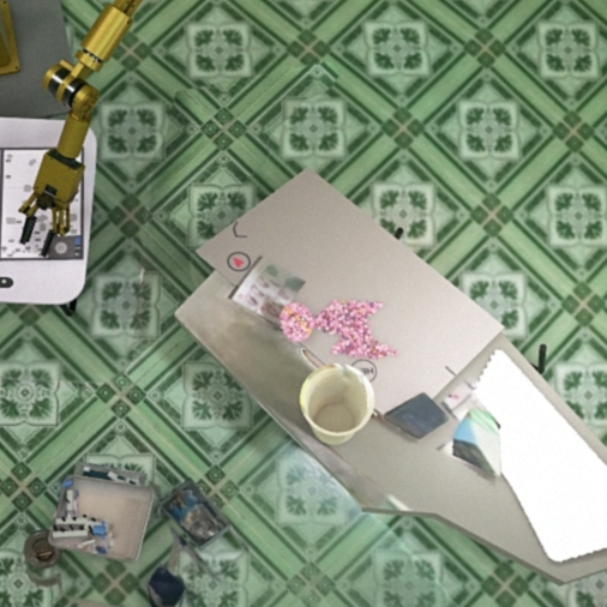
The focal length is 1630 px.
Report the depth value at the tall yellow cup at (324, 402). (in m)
3.50 meters
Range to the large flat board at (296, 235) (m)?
3.61 meters
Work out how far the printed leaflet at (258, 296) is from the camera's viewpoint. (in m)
3.57 meters
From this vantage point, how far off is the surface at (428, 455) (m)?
3.49 meters
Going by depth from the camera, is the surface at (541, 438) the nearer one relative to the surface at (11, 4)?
yes
